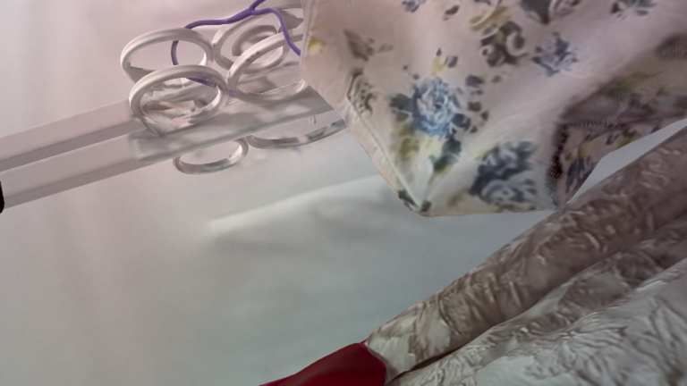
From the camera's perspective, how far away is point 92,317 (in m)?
0.911

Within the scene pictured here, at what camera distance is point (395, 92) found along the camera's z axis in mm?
569

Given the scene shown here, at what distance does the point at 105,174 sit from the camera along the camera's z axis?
0.708m

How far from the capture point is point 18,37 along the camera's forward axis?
102.3 cm

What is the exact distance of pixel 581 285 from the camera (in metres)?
0.655

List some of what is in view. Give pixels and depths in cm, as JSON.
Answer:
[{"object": "purple hanger", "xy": [238, 18], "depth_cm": 62.6}]

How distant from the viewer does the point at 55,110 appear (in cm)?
97.2

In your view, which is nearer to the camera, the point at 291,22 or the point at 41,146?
the point at 291,22

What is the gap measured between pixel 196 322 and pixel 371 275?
0.221m

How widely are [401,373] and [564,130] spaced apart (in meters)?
0.291

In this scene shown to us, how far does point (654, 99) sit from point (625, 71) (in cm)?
4.7

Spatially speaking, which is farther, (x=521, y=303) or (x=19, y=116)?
(x=19, y=116)

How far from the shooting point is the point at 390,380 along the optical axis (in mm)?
718

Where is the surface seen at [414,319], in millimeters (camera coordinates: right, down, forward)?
(72, 128, 753)

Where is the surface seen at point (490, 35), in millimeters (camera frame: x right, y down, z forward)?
(109, -117, 550)

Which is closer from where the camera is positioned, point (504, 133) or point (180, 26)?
point (504, 133)

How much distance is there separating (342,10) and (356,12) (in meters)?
0.016

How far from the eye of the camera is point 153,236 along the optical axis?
92.5 cm
